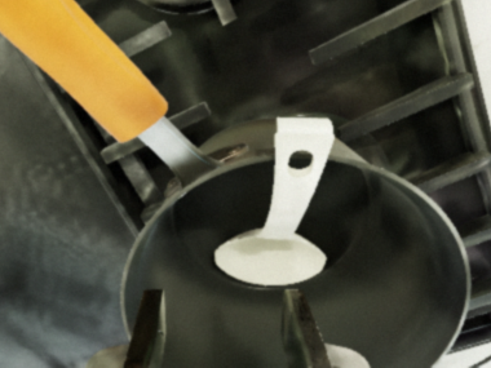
State whether the utensil seen at [253, 248] appears left or right of the gripper. Right, judging by the image.
where's the black stove grate seen at [478, 164] from the tool tip, lateral vertical and depth
Round it. 19 cm to the right, 1 cm up and 14 cm forward to get there.
What two moves in the plane perpendicular to the gripper's axis would put the TCP in line with the surface at [60, 326]? Round it. It needs 14 cm to the left and 16 cm down.
would 30 cm of forward travel leave the gripper short of the utensil seen at [253, 248]
(Y/N) N
How far should I advance the hand so its fingertips are level with the surface at [60, 326]? Round it. Something like 17 cm.
